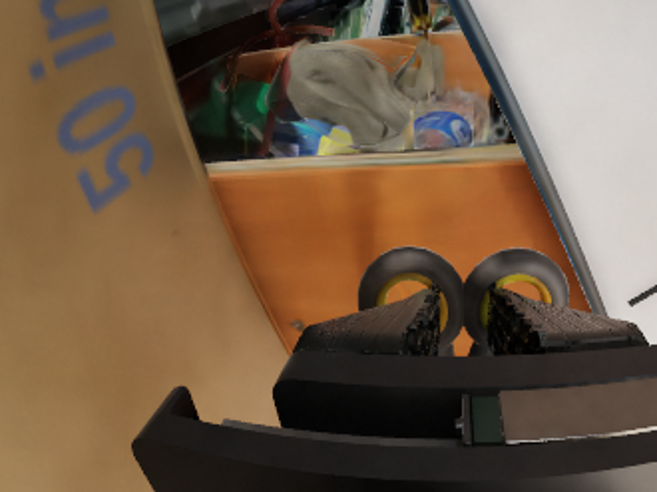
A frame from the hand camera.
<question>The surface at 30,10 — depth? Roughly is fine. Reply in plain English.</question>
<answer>0.14 m from the camera.</answer>
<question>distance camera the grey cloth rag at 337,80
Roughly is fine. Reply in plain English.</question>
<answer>0.56 m, roughly.</answer>
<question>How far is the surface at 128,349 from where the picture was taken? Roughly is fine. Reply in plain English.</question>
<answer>Estimated at 0.20 m.</answer>
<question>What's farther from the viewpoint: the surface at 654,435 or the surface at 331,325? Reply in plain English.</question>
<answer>The surface at 331,325 is deeper.</answer>
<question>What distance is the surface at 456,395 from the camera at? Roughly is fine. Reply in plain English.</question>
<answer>Its depth is about 0.06 m.</answer>
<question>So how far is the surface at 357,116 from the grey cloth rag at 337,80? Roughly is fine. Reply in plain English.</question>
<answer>0.05 m or so.</answer>
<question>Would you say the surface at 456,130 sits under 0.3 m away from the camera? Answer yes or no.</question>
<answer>No.</answer>
